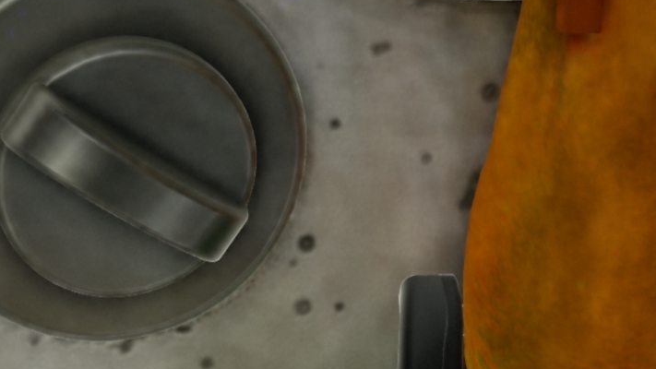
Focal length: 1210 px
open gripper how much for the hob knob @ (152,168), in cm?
About 3 cm, judging by the image.
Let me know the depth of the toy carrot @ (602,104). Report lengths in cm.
About 15 cm.
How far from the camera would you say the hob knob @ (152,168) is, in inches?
6 in.
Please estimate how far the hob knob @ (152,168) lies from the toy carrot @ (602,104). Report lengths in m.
Close to 0.06 m.
